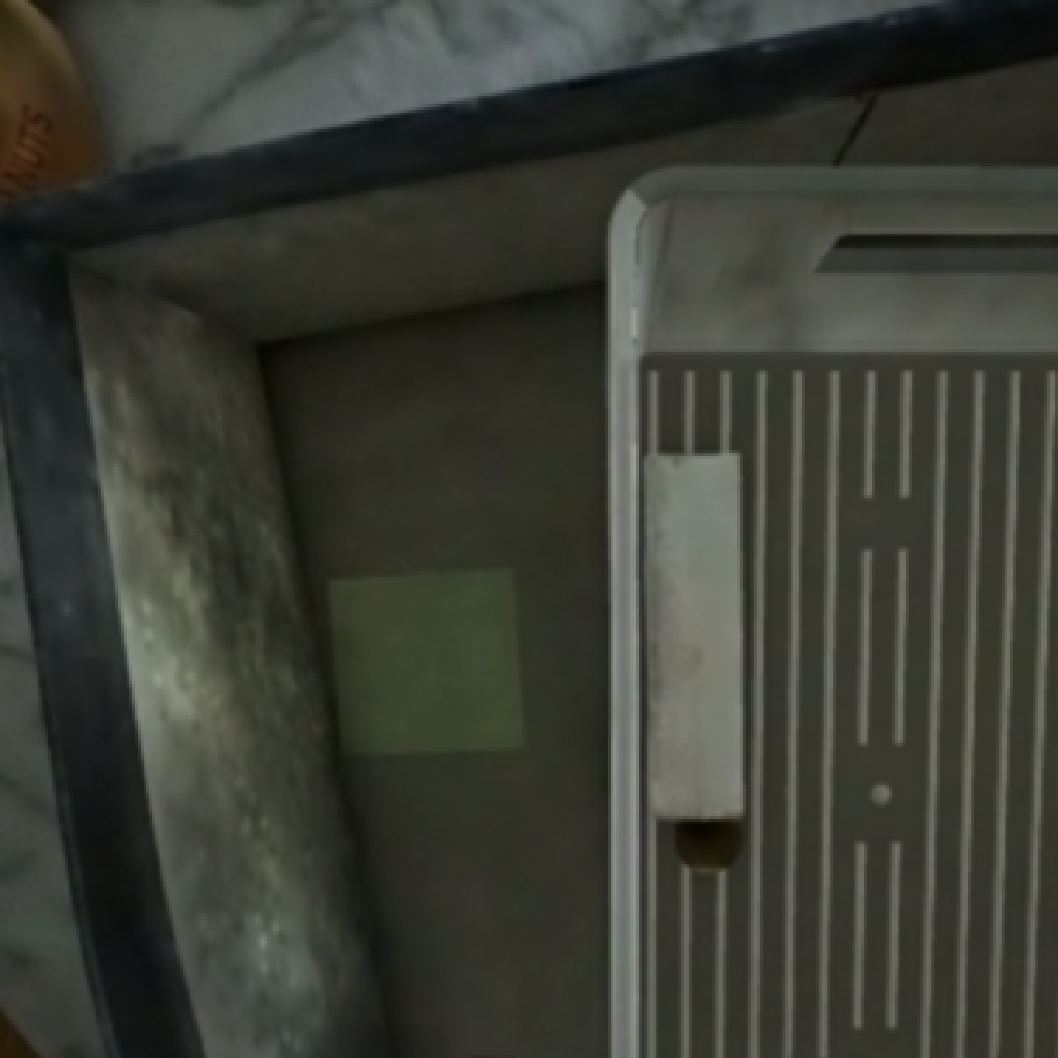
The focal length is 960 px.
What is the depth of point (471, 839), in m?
0.269
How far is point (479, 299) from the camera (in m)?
0.255
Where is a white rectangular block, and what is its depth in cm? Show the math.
Position in the image: (704, 687)
Opposite edges: (693, 453), (693, 818)
Size in the image = 818 - 453 = 365 px
Real size: about 9.4 cm
Depth = focal length * real size / size in the image = 960 * 9.4 / 365 = 24.7 cm
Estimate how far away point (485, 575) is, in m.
0.263
